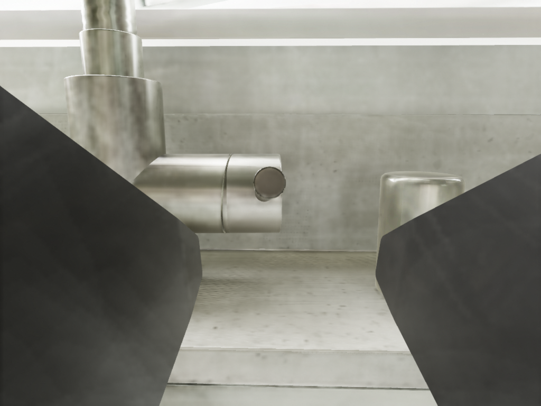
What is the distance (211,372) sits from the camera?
0.149 metres

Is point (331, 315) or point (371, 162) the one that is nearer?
point (331, 315)

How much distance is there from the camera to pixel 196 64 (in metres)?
0.246

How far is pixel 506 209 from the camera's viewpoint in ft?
0.130

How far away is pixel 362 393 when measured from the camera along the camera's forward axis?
0.493ft

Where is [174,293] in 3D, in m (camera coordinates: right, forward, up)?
(-0.017, 0.062, -0.016)

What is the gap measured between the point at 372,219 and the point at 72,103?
20.7 cm

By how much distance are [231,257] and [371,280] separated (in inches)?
3.94

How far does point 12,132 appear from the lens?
0.025 m

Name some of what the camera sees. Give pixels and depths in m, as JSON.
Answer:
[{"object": "silver tap handle", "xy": [249, 195], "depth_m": 0.174}]

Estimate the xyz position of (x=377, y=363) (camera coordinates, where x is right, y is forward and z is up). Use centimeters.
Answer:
(4.5, 14.6, -6.8)

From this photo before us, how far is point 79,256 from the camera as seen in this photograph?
1.32 inches

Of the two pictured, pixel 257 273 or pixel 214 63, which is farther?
pixel 214 63

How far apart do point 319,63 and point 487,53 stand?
116 millimetres

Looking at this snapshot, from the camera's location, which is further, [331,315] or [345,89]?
[345,89]

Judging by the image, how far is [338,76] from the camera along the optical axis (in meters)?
0.246

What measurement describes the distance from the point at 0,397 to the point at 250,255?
0.774 feet

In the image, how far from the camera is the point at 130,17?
0.563 feet
